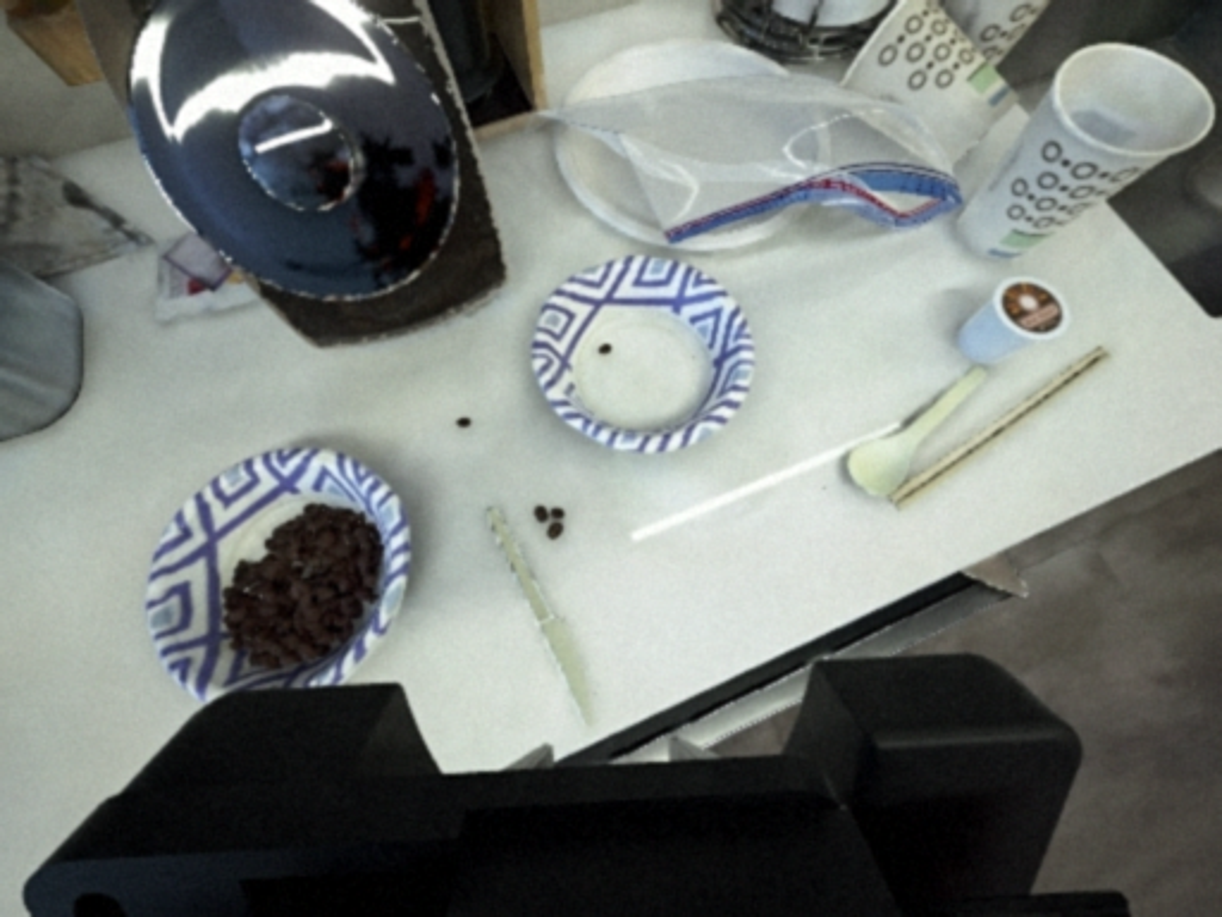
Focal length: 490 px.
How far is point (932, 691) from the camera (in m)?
0.046
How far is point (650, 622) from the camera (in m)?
0.310
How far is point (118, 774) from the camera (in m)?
0.281
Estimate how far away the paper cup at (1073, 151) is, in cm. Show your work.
Real size ~ 7.8 cm
Edge pixels: (1041, 100), (1105, 199)
Apparent size = sqrt((1105 - 1041)**2 + (199 - 100)**2) = 118 px
Distance = focal length * real size / apparent size = 490 * 7.8 / 118 = 32.4 cm
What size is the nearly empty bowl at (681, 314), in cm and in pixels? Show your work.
Real size ~ 14.9 cm
Edge pixels: (532, 354), (753, 354)
Apparent size = 753 - 532 = 221 px
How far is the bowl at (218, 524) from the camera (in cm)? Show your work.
Real size ~ 15.1 cm
Edge pixels: (148, 587), (410, 553)
Apparent size = sqrt((410 - 148)**2 + (587 - 553)**2) = 264 px
Distance = focal length * real size / apparent size = 490 * 15.1 / 264 = 28.0 cm
